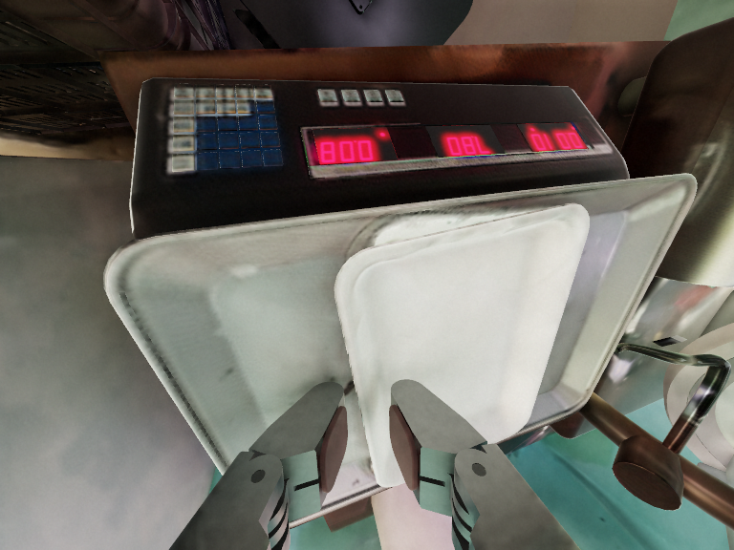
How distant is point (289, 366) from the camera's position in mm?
137

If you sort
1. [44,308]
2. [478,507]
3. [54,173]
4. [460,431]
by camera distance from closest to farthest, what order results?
[478,507]
[460,431]
[44,308]
[54,173]

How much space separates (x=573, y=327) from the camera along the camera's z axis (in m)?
0.21

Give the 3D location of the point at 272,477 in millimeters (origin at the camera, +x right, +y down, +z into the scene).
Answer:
(-35, 76, 86)

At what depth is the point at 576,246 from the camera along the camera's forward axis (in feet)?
0.44

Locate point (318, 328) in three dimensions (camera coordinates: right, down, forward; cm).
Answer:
(-2.8, 3.1, 13.3)

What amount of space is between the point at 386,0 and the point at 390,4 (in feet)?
0.04

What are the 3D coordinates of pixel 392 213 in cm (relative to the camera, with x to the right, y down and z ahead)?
(1.1, -2.7, 9.9)

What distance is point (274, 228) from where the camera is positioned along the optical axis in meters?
0.09

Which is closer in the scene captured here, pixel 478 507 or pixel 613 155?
pixel 478 507

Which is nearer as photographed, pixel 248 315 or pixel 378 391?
pixel 248 315

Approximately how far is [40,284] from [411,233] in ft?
1.40

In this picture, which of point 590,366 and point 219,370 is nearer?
point 219,370

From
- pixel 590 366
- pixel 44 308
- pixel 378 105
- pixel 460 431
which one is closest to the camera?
pixel 460 431

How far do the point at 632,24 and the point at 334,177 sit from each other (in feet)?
5.55

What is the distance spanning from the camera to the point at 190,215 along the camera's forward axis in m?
0.11

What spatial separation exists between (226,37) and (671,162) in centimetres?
98.3

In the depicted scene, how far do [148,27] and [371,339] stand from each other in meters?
0.39

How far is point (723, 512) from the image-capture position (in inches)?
7.98

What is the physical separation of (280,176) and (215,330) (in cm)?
8.6

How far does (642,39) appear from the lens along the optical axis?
0.99 metres

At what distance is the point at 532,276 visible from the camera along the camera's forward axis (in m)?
0.16

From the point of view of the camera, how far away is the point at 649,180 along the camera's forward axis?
5.30 inches
